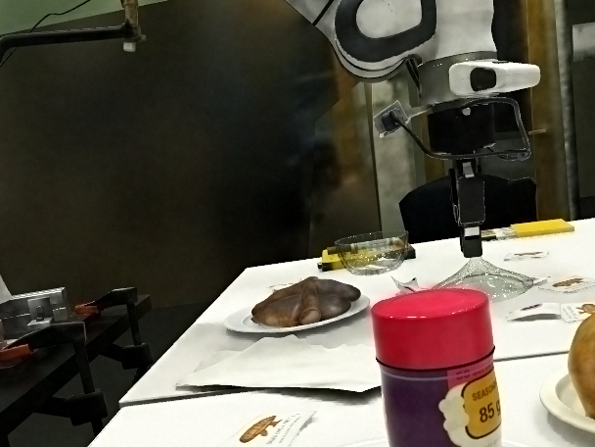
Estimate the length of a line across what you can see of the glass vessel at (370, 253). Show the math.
True size ≈ 11.3 cm
Edge pixels: (338, 258), (408, 248)
Size in pixels = √((408 - 338)² + (258 - 248)²) = 71 px
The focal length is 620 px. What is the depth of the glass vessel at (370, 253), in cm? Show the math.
Depth = focal length · true size / size in pixels = 620 · 11.3 / 71 = 98.7 cm
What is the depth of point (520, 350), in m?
0.549
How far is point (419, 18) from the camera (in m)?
0.666
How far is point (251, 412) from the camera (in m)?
0.510
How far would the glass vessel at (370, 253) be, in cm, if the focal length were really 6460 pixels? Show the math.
Depth = focal length · true size / size in pixels = 6460 · 11.3 / 71 = 1028.1 cm
